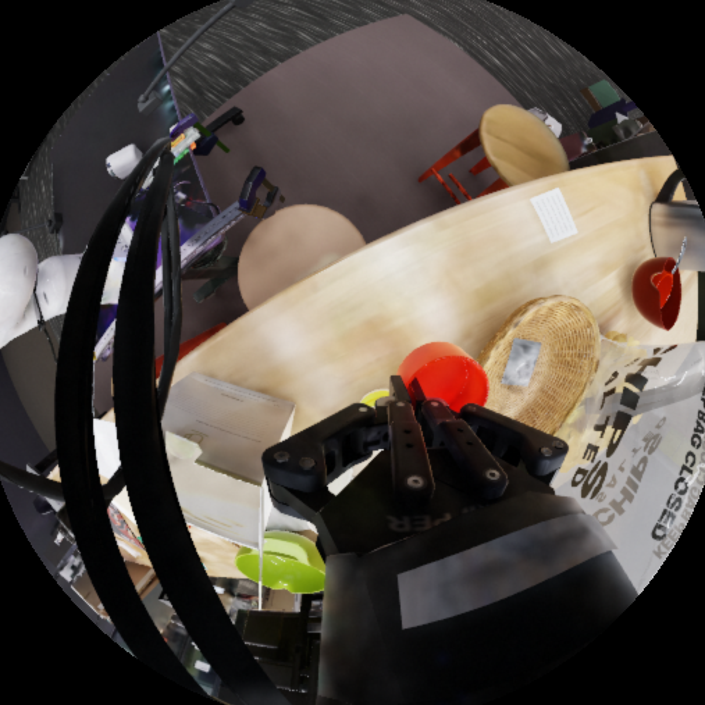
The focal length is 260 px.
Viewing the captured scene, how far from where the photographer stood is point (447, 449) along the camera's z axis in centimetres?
9.3

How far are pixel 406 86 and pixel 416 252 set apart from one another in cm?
150.1

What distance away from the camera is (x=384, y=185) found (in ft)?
3.497

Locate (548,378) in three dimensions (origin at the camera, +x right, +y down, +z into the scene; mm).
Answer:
(258, 35, 272)

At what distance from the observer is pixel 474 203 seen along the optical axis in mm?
250

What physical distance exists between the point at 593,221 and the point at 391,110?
1.282m

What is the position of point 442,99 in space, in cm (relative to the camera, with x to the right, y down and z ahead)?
(50.3, -141.0, 88.3)

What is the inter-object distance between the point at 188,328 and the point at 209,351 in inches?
48.56

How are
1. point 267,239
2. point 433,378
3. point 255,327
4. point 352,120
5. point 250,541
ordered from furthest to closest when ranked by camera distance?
point 352,120 → point 267,239 → point 255,327 → point 250,541 → point 433,378

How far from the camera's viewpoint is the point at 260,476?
191 mm

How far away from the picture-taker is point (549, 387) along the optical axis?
0.271m

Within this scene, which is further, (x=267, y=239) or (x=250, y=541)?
(x=267, y=239)

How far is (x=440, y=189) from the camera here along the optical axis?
1.062 metres

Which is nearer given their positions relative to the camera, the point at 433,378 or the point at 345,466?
the point at 345,466

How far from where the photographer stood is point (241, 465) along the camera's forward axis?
19.4 centimetres

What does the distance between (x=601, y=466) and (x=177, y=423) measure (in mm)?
459

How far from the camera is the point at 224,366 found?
0.314 meters
